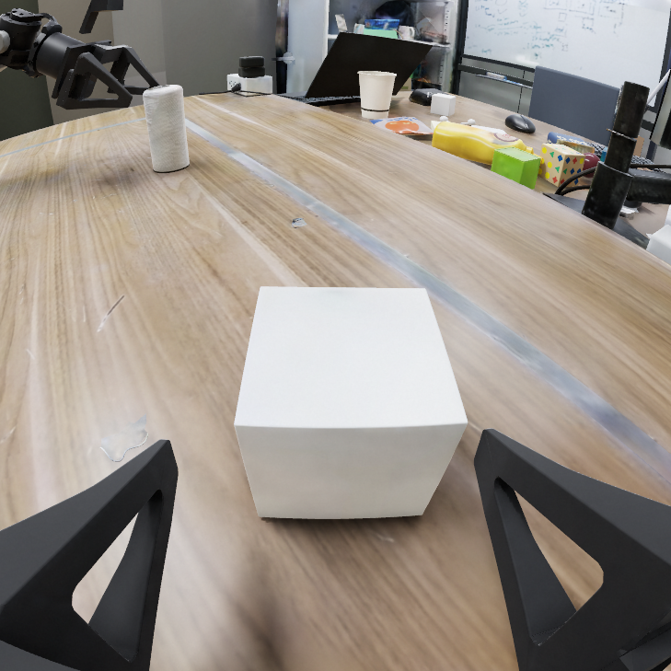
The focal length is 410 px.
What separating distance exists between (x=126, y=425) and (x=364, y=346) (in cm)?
12.6

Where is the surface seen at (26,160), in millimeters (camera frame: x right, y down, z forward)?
(-538, -286, 525)

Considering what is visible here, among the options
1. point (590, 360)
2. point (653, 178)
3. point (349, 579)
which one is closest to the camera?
point (349, 579)

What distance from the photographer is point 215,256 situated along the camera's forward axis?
0.297 m

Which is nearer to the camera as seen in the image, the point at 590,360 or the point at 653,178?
the point at 590,360

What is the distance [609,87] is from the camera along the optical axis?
1.155 meters

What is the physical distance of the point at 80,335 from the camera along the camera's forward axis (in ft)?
0.735

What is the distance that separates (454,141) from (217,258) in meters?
0.484

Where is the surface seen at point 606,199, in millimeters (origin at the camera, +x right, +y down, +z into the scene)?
(322, -150, 396)

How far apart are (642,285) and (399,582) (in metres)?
0.316

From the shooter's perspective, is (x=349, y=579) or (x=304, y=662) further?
(x=349, y=579)

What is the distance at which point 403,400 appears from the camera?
11.8 cm

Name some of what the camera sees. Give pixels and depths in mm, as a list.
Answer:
- white string spool (168, 157): 424 mm
- white cube (326, 391): 120 mm

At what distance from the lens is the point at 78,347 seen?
216 millimetres

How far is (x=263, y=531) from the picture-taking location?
14.9 centimetres

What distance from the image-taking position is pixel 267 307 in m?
0.148

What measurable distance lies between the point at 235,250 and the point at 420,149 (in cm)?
35.8

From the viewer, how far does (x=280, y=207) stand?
0.364m
